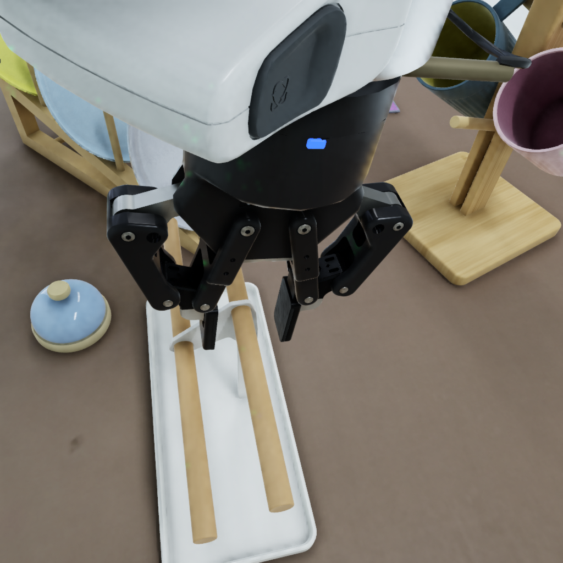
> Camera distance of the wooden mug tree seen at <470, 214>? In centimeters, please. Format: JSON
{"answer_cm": 55.0}
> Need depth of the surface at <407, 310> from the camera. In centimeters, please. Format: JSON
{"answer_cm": 47.9}
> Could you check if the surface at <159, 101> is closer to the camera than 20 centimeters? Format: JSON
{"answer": true}
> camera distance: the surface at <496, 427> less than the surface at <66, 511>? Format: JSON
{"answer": false}
